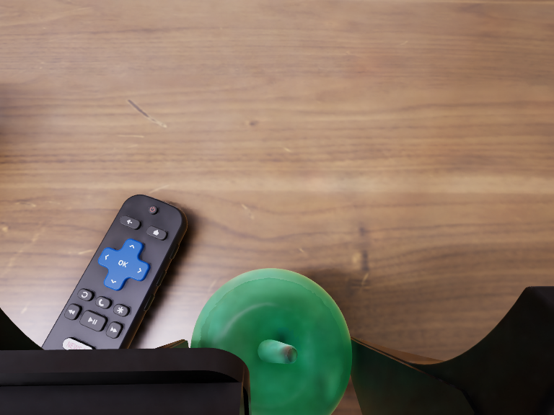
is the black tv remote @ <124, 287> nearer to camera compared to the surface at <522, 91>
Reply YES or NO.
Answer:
YES.
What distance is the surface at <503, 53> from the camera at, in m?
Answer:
0.264 m.
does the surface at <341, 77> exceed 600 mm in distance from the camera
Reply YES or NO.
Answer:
NO.
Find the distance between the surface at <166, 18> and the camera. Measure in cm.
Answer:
26.8 cm.
